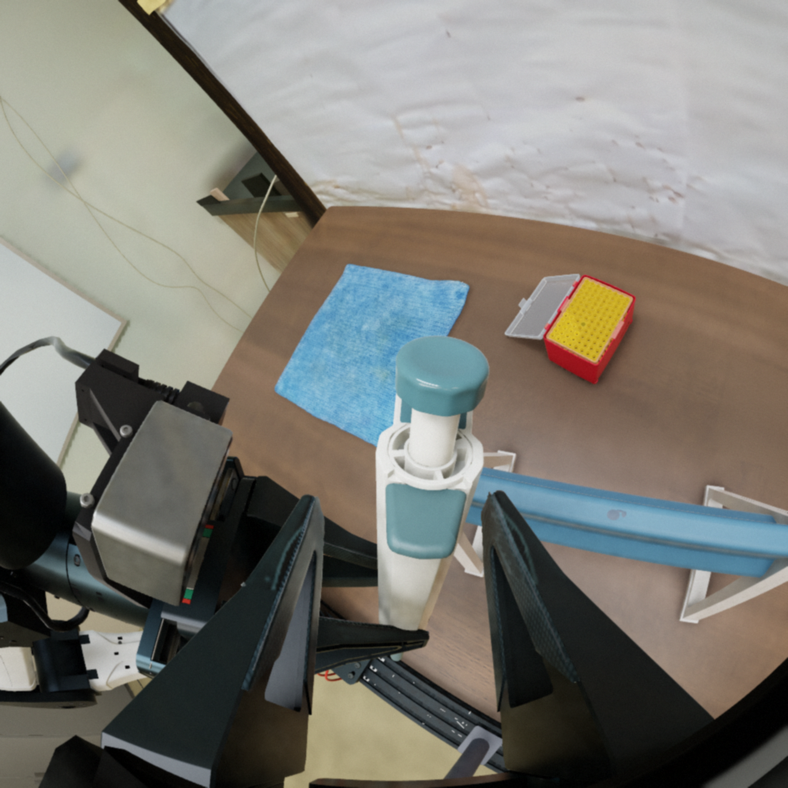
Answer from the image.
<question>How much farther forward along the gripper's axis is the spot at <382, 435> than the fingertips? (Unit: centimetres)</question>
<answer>About 0.6 cm</answer>
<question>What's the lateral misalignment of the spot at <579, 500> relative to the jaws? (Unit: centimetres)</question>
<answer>10.7 cm right</answer>
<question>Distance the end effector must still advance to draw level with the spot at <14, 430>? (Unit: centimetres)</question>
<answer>About 0.6 cm</answer>
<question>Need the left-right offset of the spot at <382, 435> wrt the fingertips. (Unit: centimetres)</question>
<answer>0.6 cm left</answer>
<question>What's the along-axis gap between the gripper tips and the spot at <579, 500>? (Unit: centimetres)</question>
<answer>About 6.2 cm</answer>
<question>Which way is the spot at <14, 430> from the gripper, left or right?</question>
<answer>Left</answer>
